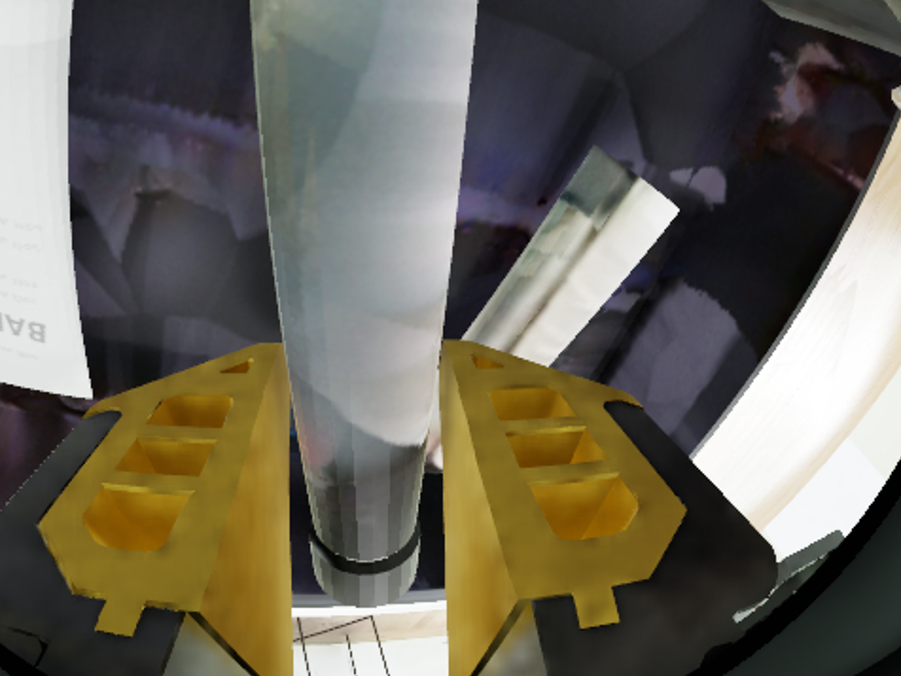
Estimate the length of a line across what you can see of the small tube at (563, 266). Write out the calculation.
Physical size: about 2.6 cm
Opposite edges: (528, 242), (607, 297)
Size in the image = sqrt((607 - 528)^2 + (297 - 242)^2) = 96 px
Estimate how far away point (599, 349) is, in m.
0.183
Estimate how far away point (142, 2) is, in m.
0.098
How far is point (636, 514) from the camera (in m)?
0.047
